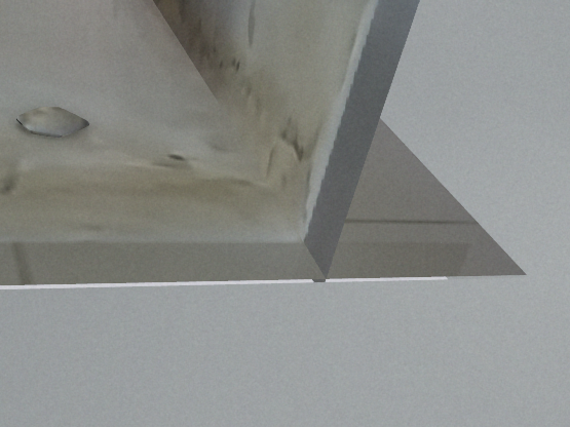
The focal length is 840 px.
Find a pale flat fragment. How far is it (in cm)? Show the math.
Location: (61, 120)
Edges: (18, 122), (88, 122)
Apparent size = 88 - 18 = 70 px
Physical size ≈ 3.9 cm
Depth = focal length * physical size / apparent size = 840 * 3.9 / 70 = 46.8 cm
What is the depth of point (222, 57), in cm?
57.6
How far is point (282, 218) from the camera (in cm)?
47.8
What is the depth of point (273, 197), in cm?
49.4
